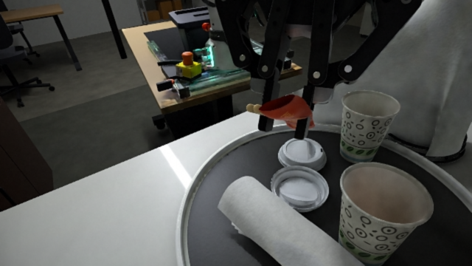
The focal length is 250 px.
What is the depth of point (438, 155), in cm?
46.5
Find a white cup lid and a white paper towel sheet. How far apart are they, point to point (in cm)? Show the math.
White cup lid: at (311, 183), depth ≈ 43.7 cm
White paper towel sheet: at (272, 230), depth ≈ 32.4 cm
Difference across the image ≈ 9.2 cm
Depth difference = 43.7 - 32.4 = 11.3 cm
Straight-line distance = √(difference across the image² + depth difference²) = √(9.2² + 11.3²) = 14.6 cm
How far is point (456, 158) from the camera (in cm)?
48.4
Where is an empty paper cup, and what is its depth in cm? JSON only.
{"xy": [357, 136], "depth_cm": 42.7}
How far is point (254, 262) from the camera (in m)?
0.34
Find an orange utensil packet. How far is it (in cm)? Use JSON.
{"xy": [295, 108], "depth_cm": 14.1}
